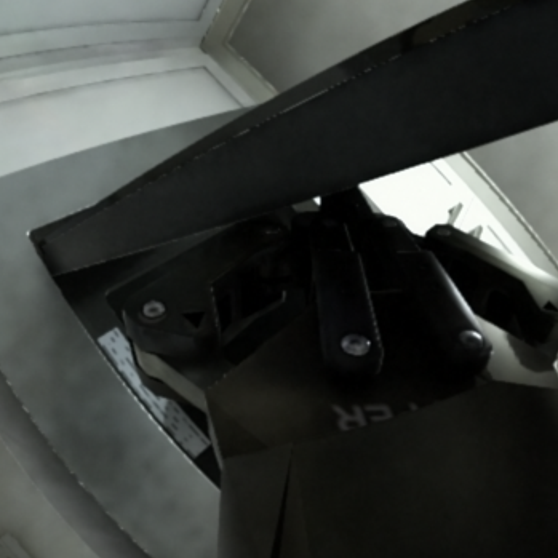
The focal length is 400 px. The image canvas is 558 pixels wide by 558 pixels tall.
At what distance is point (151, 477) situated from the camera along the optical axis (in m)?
0.26

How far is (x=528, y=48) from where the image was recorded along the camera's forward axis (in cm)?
6.2

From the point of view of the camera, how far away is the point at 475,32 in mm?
67

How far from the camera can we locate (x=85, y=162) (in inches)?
13.85

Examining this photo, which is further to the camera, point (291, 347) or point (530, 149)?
point (530, 149)

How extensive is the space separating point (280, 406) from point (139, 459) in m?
0.24

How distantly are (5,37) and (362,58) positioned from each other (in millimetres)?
884

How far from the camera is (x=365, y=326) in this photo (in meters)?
0.08

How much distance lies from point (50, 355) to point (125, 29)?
905 mm

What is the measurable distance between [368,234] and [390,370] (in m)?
0.06

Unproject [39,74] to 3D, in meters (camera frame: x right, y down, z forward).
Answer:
(-0.574, -0.451, 0.728)

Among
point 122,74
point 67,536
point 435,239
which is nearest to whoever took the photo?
point 435,239

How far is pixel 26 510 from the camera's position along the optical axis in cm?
60.5

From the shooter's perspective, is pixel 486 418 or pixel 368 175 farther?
pixel 368 175

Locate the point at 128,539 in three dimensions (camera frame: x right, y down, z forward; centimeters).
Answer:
(-11.0, 20.7, 25.0)

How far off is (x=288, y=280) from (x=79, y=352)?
22.0 cm

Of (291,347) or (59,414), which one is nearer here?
(291,347)

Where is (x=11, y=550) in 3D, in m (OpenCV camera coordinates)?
(-0.500, 0.573, 0.543)

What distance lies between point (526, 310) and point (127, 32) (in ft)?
3.51

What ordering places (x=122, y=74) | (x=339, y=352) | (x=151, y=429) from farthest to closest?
(x=122, y=74), (x=151, y=429), (x=339, y=352)

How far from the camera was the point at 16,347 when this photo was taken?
0.25 meters

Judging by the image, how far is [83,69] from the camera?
2.573 feet

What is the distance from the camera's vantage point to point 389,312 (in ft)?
0.32
